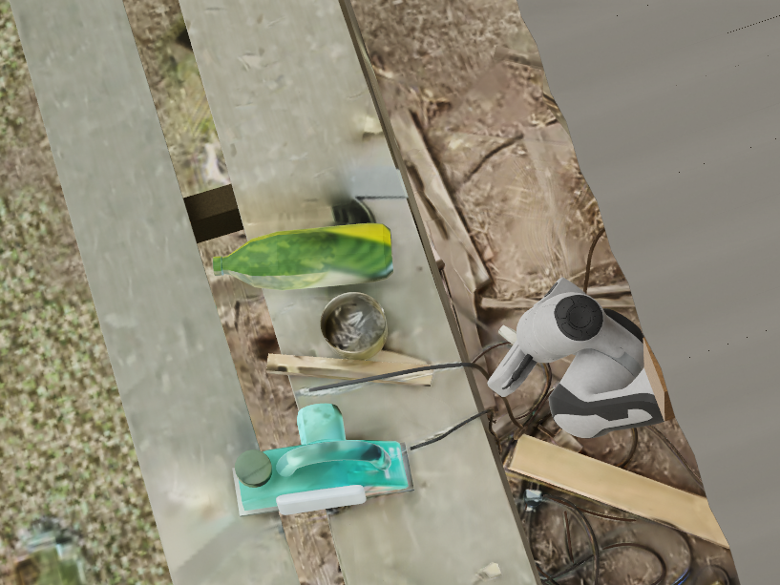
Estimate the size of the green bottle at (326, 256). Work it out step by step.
Actual size ≈ 26.8 cm
Edge pixels: (229, 265), (392, 250)
Apparent size = sqrt((392 - 229)^2 + (265 - 250)^2) = 164 px
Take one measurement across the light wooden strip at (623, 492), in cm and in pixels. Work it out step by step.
Actual size ≈ 7.6 cm
Edge pixels: (618, 508), (631, 472)
Apparent size = sqrt((631 - 618)^2 + (508 - 472)^2) = 38 px
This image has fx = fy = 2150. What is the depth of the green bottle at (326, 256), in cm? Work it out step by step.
Depth = focal length * actual size / apparent size = 2150 * 26.8 / 164 = 351.3 cm
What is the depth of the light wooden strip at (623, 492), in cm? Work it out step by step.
Depth = focal length * actual size / apparent size = 2150 * 7.6 / 38 = 430.0 cm
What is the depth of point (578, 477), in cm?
420.0
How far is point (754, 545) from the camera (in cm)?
164.2
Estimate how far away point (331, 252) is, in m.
3.49
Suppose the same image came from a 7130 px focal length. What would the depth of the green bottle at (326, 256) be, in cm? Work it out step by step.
Depth = focal length * actual size / apparent size = 7130 * 26.8 / 164 = 1165.1 cm
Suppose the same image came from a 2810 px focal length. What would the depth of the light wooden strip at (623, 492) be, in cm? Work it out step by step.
Depth = focal length * actual size / apparent size = 2810 * 7.6 / 38 = 562.0 cm
